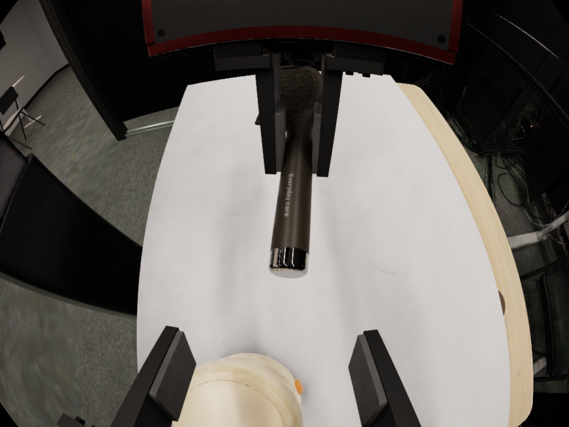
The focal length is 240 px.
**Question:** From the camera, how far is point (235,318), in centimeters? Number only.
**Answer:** 24.1

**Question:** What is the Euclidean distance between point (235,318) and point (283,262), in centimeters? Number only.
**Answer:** 17.9

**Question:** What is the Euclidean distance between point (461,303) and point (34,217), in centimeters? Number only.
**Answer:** 57.3

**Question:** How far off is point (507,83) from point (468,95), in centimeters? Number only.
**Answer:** 36.8

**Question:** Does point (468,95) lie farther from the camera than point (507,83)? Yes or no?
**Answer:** yes

